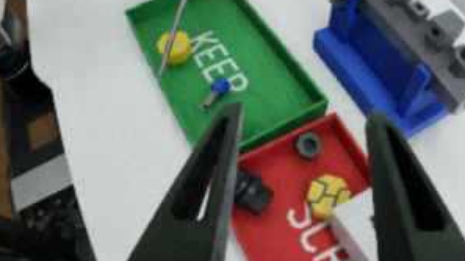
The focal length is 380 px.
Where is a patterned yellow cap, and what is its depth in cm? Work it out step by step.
Pixel: (323, 202)
Opposite edges: (321, 218), (335, 176)
Apparent size = √((335 − 321)² + (218 − 176)²) = 44 px
Physical size ≈ 4.1 cm
Distance = focal length × physical size ÷ apparent size = 380 × 4.1 ÷ 44 = 35.4 cm
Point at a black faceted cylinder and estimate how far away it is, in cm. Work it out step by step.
Pixel: (257, 191)
Opposite edges: (240, 210), (258, 175)
Apparent size = √((258 − 240)² + (210 − 175)²) = 39 px
Physical size ≈ 3.6 cm
Distance = focal length × physical size ÷ apparent size = 380 × 3.6 ÷ 39 = 35.1 cm
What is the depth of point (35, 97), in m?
0.544
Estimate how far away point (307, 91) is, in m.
0.415
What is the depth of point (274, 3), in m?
0.499
